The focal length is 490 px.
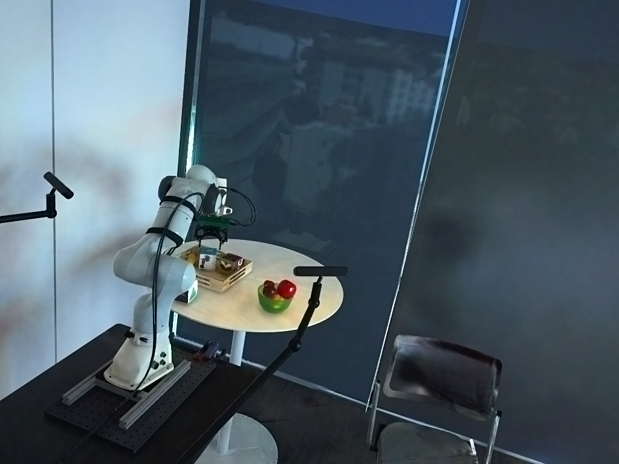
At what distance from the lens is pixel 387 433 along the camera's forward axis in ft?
6.812

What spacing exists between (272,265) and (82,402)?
116.5 centimetres

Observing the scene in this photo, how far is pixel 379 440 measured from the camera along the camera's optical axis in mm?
2042

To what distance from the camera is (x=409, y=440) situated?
2063 millimetres

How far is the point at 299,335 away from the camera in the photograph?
129.9cm

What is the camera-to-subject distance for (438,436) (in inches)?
82.97

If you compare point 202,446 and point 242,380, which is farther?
point 242,380

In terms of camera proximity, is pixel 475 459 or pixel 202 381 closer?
pixel 202 381

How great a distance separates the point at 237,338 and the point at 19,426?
111.8 cm

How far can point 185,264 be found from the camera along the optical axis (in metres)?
1.472

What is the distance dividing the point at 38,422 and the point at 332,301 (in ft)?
3.996

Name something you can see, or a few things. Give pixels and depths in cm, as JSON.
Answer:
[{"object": "green bowl", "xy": [264, 302], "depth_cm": 196.5}, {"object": "patterned toy cube", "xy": [207, 263], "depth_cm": 225.4}, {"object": "chair", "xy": [433, 372], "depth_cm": 209.7}]

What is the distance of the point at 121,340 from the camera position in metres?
1.780

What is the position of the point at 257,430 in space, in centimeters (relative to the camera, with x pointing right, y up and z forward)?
(-30.0, -115.2, 282.5)

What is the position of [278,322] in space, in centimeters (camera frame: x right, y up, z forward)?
(-12.2, -36.4, 194.6)

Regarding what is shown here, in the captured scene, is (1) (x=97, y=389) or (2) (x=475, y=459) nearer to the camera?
(1) (x=97, y=389)

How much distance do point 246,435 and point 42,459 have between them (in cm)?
165.2

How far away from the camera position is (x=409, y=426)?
2.135 meters
